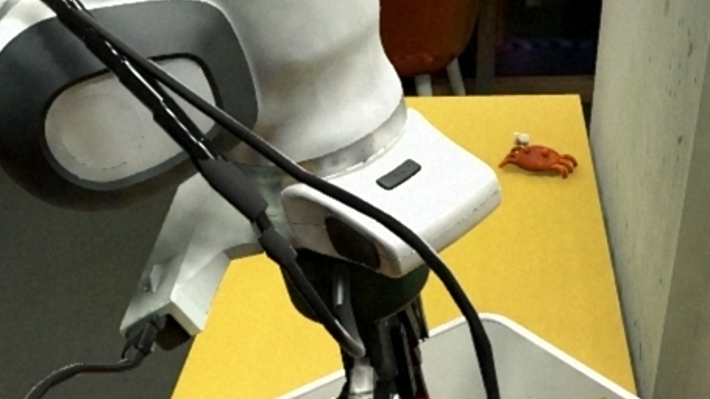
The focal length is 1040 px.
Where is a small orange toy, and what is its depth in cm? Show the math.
Pixel: (537, 162)
Opposite edges: (510, 150), (577, 162)
Size in the image = sqrt((577 - 510)^2 + (162 - 150)^2) = 68 px
Actual size ≈ 9.3 cm
Depth = focal length * actual size / size in the image = 1040 * 9.3 / 68 = 142.2 cm
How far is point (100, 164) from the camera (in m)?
0.42
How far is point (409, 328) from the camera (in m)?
0.57
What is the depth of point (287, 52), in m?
0.42
